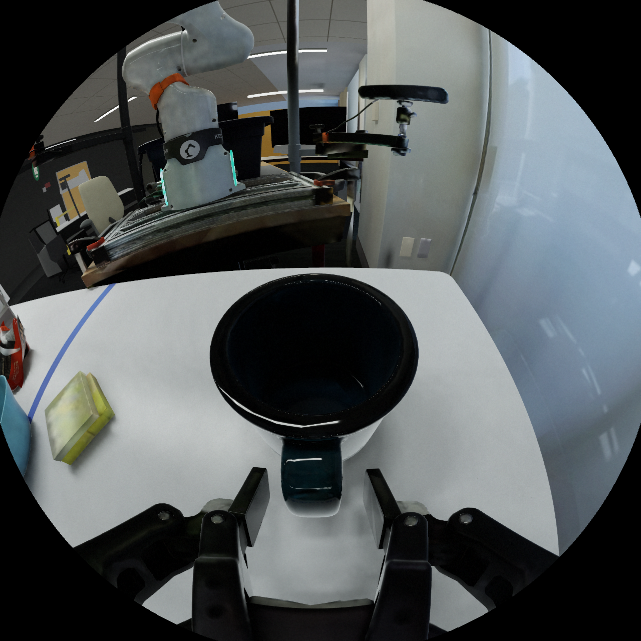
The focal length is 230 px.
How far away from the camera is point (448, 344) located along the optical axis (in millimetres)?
222

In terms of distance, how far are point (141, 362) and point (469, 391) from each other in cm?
34.0

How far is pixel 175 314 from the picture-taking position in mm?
257

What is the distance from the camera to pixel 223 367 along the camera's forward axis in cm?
9.6

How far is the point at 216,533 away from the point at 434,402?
18.6cm

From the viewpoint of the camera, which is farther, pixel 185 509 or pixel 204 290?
pixel 204 290

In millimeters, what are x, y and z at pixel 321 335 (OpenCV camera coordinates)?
(1, 11, 175)

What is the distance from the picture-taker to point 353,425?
7.8 centimetres

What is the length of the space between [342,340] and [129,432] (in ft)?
0.700

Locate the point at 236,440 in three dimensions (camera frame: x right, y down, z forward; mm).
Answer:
(-65, 93, 154)

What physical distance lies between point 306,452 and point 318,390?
9.4cm

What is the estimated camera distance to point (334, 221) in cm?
46.7

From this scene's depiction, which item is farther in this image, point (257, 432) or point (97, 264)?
point (97, 264)

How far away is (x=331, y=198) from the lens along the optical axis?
42.5 cm

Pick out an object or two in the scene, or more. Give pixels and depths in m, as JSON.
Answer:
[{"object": "dark teal cup", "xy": [324, 389], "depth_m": 0.174}, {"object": "yellow-green square block", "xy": [89, 433], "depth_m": 0.125}]

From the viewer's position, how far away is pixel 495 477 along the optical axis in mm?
119

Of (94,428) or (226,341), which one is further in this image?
(94,428)

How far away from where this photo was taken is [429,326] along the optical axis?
24.1cm
